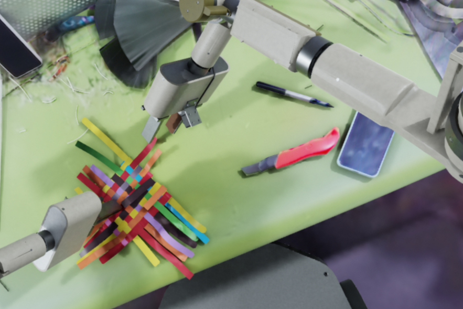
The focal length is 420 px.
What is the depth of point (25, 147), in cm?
94.0
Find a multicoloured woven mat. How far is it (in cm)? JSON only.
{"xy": [143, 207], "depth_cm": 85.7}
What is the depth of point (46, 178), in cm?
91.8
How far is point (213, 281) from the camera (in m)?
1.211
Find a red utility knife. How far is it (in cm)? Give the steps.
Position in the image: (282, 157)
Edge pixels: (253, 174), (339, 136)
Span in pixels = √((339 - 253)² + (174 - 136)²) = 94 px
True span ≈ 17.2 cm
Depth = focal length × true span / span in pixels = 420 × 17.2 / 94 = 76.9 cm
